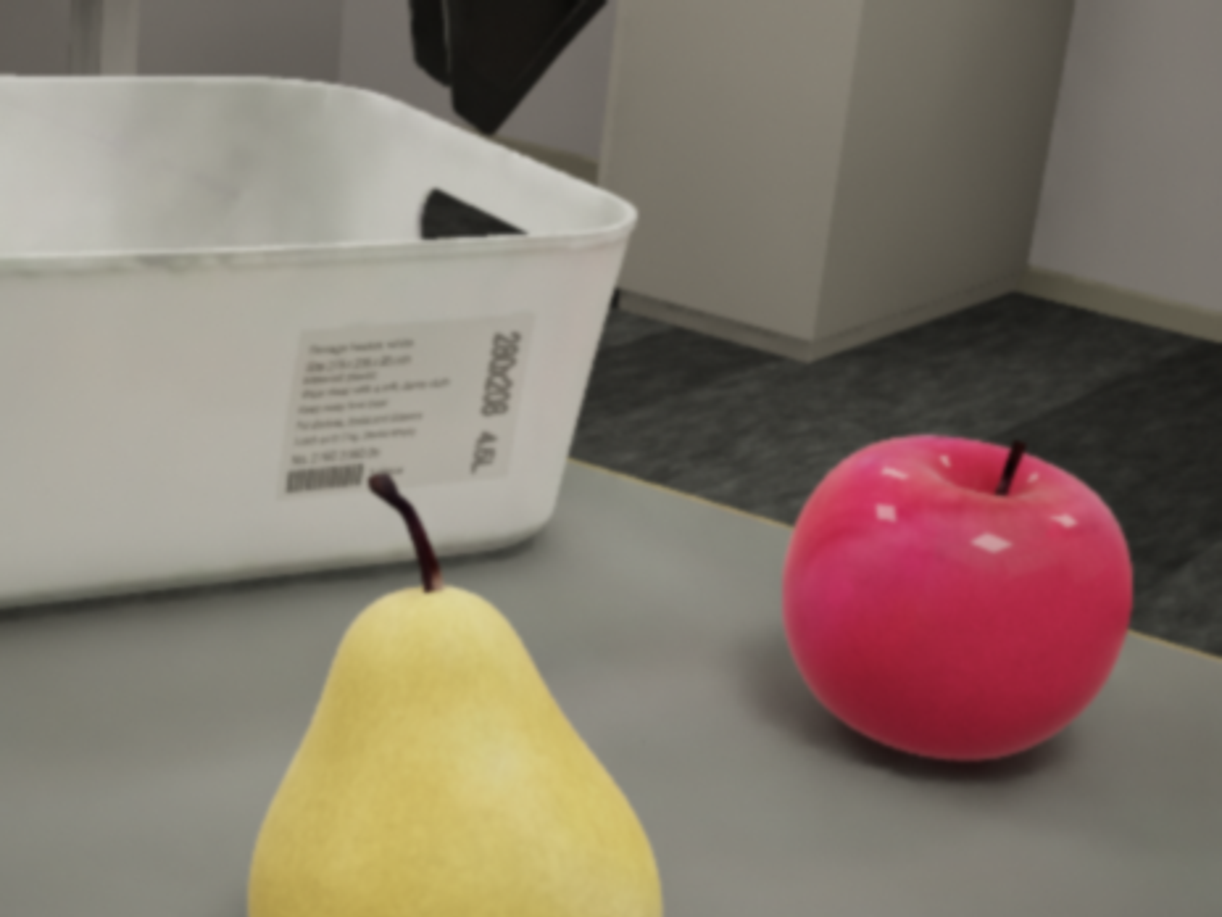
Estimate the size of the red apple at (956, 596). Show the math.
True size ≈ 8.0 cm
Edge pixels: (782, 596), (1131, 596)
Apparent size = 1131 - 782 = 349 px
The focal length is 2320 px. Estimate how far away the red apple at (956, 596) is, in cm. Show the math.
Depth = focal length × true size / apparent size = 2320 × 8.0 / 349 = 53.2 cm
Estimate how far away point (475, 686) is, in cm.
38.5
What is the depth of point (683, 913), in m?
0.471
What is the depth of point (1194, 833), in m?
0.530
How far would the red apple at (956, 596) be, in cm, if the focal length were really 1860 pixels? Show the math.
Depth = focal length × true size / apparent size = 1860 × 8.0 / 349 = 42.6 cm
